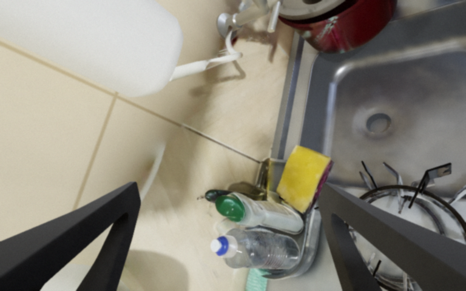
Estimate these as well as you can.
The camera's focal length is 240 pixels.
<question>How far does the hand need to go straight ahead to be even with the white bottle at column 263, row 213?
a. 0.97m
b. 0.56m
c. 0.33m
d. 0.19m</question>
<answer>d.</answer>
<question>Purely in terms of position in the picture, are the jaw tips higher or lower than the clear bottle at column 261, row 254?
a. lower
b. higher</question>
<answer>b.</answer>
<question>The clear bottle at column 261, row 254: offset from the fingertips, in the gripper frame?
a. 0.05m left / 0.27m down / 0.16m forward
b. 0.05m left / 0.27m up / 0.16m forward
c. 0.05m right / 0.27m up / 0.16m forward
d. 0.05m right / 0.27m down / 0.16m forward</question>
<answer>d.</answer>
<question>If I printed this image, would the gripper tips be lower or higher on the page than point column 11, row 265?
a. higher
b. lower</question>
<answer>a.</answer>
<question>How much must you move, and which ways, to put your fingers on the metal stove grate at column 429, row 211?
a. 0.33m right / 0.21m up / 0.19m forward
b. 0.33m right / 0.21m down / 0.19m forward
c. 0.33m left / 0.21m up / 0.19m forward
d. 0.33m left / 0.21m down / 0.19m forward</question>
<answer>b.</answer>
